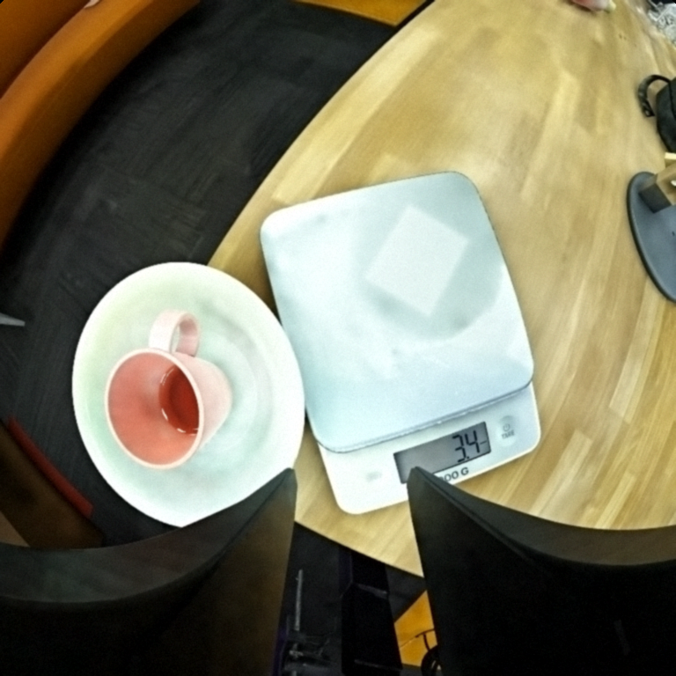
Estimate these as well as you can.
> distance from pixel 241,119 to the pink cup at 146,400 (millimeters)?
1177 mm
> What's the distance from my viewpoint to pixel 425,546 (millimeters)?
79 mm
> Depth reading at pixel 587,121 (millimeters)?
222 mm
